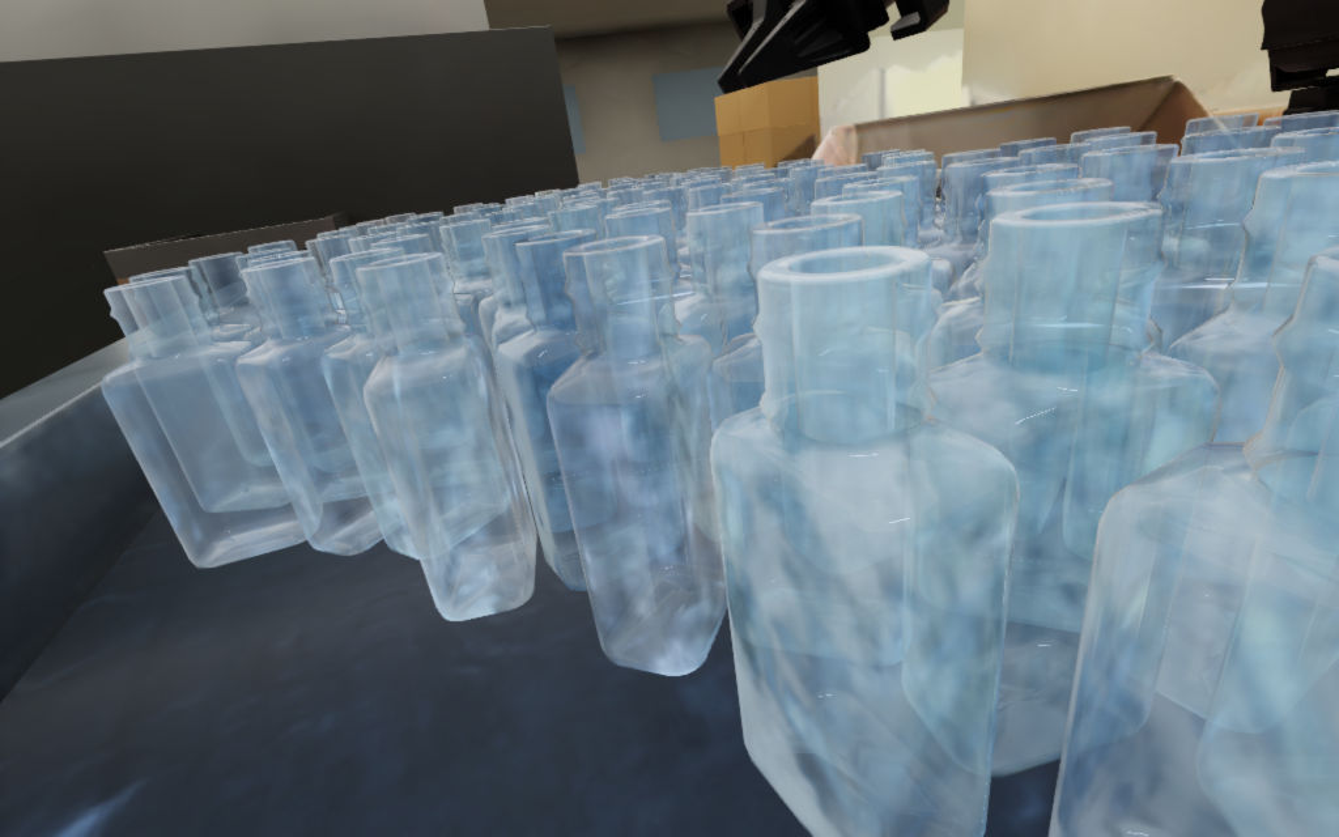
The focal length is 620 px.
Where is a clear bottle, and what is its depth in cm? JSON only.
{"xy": [657, 372], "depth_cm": 10.3}
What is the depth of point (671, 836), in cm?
9.4
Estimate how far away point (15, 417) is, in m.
0.191
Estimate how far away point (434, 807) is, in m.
0.104
